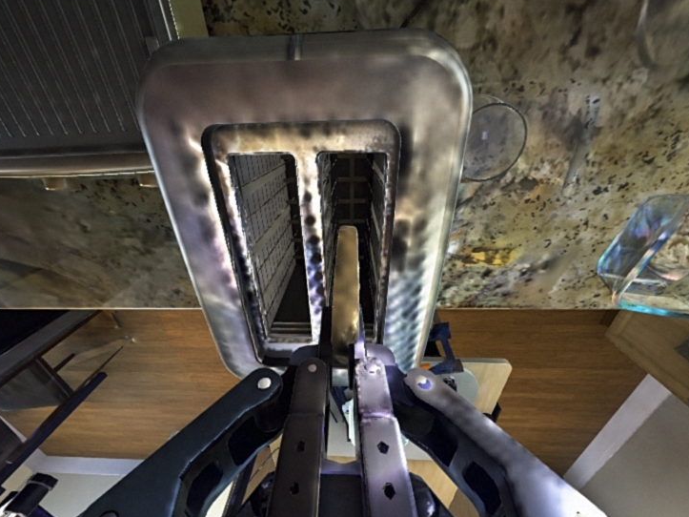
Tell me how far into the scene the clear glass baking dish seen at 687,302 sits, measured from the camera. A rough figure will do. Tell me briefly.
Estimated at 14 inches.
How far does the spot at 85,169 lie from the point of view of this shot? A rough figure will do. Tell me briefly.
That's 10 inches.
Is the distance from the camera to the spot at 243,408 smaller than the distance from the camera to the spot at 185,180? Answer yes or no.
yes
